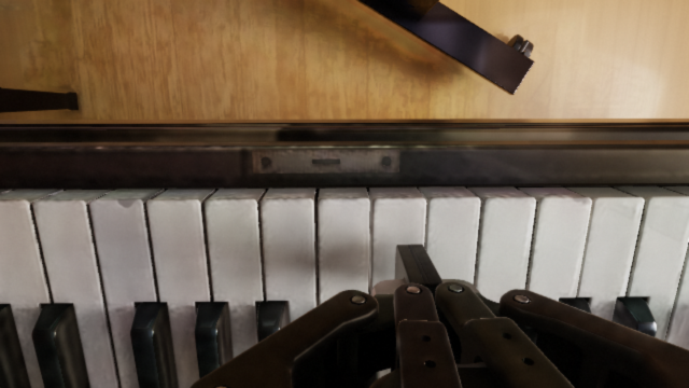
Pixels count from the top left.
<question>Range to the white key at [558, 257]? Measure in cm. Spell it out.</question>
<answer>Eighteen centimetres</answer>
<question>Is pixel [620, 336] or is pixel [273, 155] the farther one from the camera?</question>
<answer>Pixel [273, 155]</answer>
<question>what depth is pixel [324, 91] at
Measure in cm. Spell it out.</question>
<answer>Eighty-nine centimetres</answer>
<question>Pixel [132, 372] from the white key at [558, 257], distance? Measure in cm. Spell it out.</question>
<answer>Twenty centimetres</answer>
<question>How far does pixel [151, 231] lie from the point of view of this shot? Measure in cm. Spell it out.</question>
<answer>Seventeen centimetres</answer>
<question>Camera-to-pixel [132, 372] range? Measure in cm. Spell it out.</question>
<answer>Nineteen centimetres</answer>
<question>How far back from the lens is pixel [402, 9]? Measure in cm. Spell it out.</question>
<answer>Seventy-four centimetres</answer>
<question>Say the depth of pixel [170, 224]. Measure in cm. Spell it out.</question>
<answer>Seventeen centimetres</answer>
